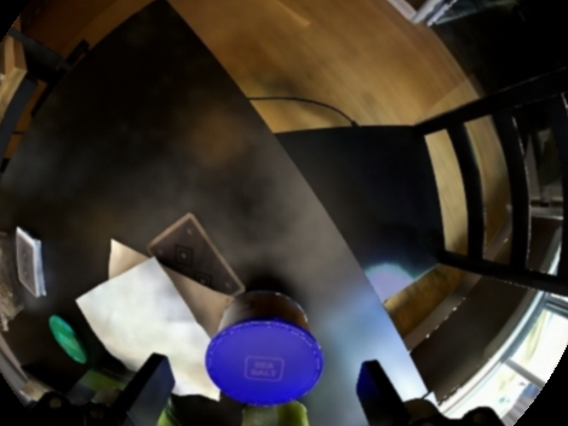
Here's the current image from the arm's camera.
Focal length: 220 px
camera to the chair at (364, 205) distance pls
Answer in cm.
50.5 centimetres
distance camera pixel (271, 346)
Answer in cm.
13.3 centimetres
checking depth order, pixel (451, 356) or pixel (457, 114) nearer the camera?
Pixel (457, 114)
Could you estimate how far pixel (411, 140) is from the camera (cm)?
50.3 centimetres
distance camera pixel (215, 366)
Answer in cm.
13.1 centimetres
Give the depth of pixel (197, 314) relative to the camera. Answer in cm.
19.2 centimetres
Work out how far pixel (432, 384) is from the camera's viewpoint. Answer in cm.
66.1 centimetres
